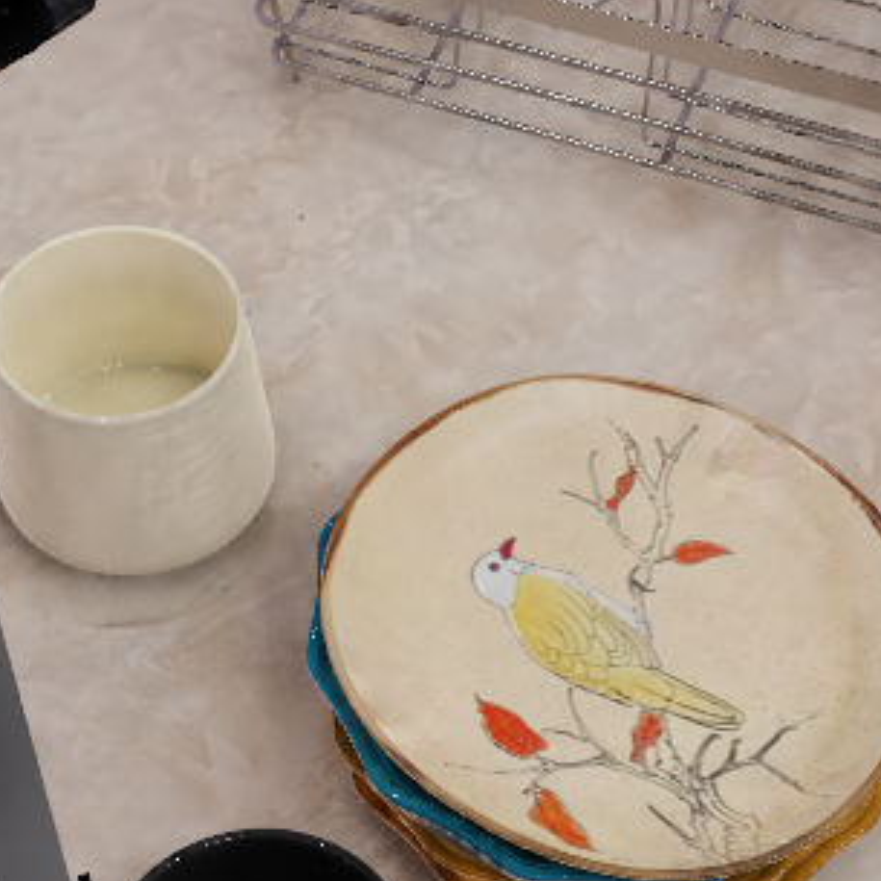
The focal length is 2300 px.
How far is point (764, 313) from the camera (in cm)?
92.2
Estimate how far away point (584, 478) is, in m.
0.80
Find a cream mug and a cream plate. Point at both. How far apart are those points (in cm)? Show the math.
Cream mug: at (105, 463), depth ~ 78.0 cm
Cream plate: at (680, 625), depth ~ 76.9 cm
Difference across the image ~ 20.2 cm
Depth difference = 78.0 - 76.9 = 1.1 cm
Distance = sqrt(difference across the image**2 + depth difference**2) = sqrt(20.2**2 + 1.1**2) = 20.2 cm
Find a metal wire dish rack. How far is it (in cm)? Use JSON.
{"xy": [524, 7], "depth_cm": 86.2}
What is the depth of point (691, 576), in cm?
78.2
